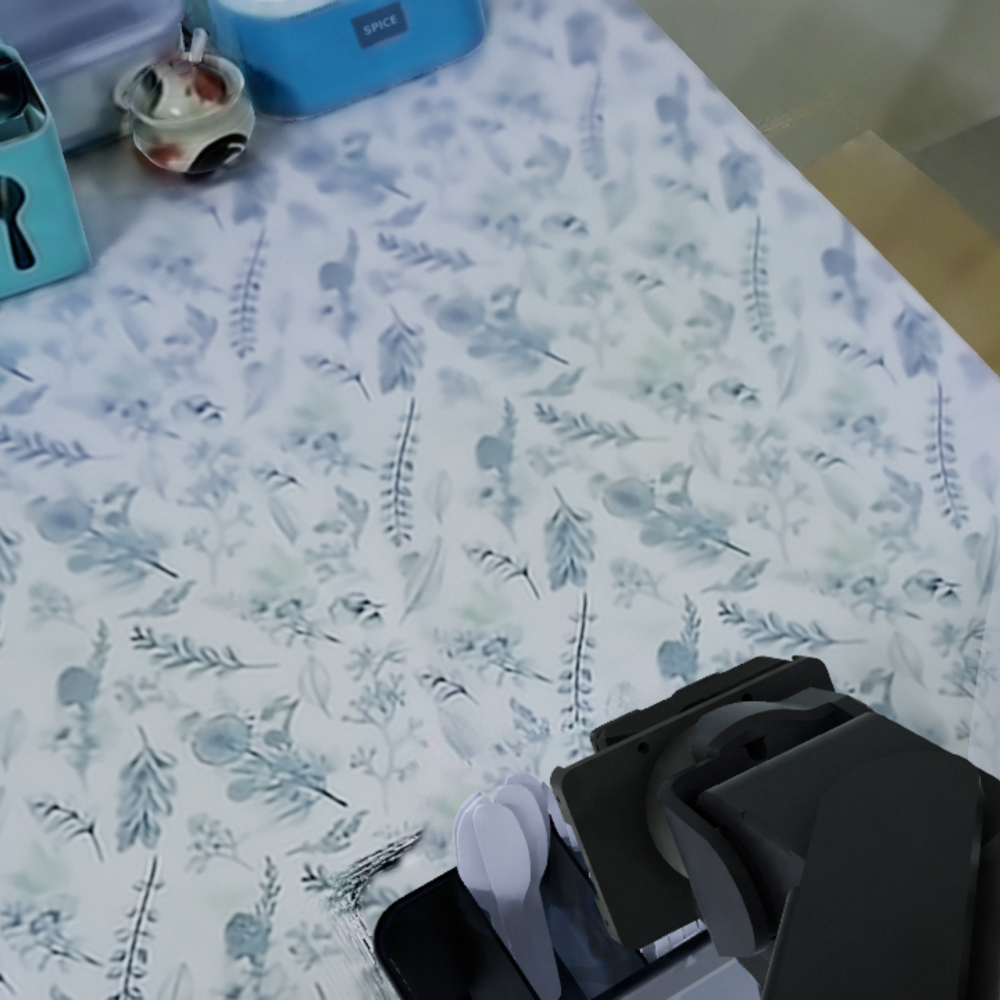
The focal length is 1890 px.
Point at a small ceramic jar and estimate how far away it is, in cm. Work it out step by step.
Pixel: (178, 121)
Opposite edges: (146, 156), (240, 69)
Span in pixels = √((240 - 146)² + (156 - 69)²) = 128 px
Physical span ≈ 8.0 cm
Depth = focal length × physical span / span in pixels = 1890 × 8.0 / 128 = 118.1 cm
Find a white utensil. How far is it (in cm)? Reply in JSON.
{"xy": [500, 864], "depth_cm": 78.0}
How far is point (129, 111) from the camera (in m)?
1.22
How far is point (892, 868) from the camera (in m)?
0.46
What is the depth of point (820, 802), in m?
0.52
